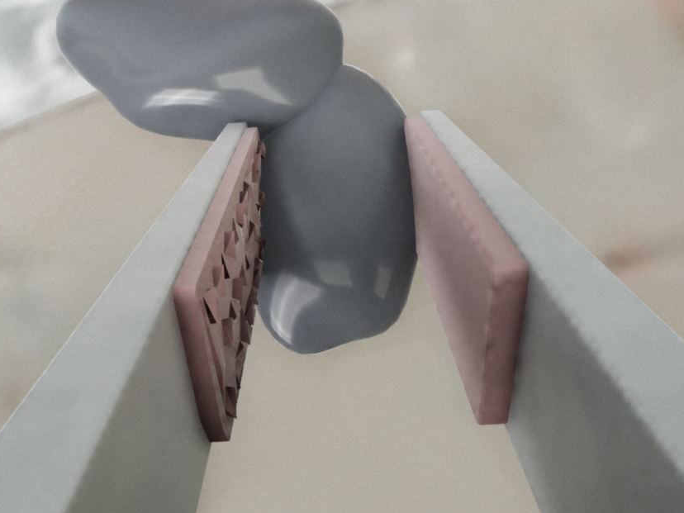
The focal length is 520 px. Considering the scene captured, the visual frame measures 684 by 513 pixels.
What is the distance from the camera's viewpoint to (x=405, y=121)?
9.1 cm

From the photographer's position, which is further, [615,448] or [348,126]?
[348,126]

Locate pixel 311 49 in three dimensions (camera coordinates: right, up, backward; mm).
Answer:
(-5, 37, -93)

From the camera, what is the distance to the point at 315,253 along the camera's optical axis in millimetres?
82

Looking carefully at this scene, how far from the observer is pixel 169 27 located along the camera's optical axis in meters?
0.094

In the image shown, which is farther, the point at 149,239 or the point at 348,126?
the point at 348,126

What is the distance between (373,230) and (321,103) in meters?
0.026

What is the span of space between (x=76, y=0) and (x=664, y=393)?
11.5 cm

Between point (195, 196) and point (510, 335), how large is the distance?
0.127ft

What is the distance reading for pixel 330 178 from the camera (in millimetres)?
87

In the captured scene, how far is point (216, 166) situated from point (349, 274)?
0.026 meters

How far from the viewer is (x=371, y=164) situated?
0.287ft

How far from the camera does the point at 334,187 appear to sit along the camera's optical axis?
0.086 meters

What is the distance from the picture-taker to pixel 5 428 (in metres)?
0.031

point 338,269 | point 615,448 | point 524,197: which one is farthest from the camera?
point 338,269

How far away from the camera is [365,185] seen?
0.282 feet

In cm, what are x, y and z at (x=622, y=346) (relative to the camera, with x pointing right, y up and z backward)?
(1.9, -0.6, -3.4)

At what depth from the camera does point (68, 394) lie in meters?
0.033

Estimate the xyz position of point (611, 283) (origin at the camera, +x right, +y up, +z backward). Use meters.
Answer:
(0.021, -0.002, -0.041)

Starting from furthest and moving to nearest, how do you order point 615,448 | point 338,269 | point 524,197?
point 338,269, point 524,197, point 615,448

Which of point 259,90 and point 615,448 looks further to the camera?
point 259,90
